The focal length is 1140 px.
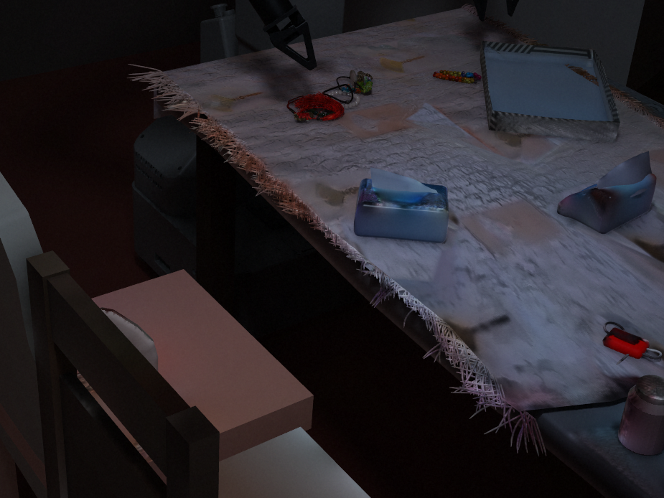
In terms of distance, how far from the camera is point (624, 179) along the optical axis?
173.4 cm

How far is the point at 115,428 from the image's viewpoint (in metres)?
1.291

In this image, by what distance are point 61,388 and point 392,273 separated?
1.624 ft

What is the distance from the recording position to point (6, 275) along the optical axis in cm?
135.5

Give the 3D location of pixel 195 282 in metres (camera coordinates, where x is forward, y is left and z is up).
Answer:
(2.070, 0.247, -0.061)

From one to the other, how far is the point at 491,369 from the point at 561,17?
1892mm

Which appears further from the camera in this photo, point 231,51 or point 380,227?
point 231,51

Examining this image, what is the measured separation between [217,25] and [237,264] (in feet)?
1.847

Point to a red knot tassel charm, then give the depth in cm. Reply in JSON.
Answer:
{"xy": [319, 100], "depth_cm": 203.2}

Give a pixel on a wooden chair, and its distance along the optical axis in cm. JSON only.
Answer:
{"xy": [291, 463], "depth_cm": 168.8}

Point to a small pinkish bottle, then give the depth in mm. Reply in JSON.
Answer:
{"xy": [647, 439], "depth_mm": 1308}

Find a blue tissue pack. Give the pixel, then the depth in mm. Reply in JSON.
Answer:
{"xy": [416, 212], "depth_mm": 1657}

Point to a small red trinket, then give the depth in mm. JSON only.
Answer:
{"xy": [624, 346], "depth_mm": 1477}

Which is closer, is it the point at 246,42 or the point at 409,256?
the point at 409,256

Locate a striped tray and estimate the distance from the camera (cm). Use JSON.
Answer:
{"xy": [550, 97], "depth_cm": 214.5}

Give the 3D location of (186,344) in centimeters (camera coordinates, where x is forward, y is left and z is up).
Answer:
(191.3, 24.5, -16.1)

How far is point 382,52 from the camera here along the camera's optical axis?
2279mm

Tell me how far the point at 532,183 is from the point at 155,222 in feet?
3.731

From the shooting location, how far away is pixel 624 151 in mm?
1982

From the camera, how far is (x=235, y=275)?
8.156ft

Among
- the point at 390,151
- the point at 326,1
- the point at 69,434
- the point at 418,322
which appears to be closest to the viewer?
the point at 69,434

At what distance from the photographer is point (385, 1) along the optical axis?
3724 millimetres

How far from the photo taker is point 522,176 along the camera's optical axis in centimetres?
188.1
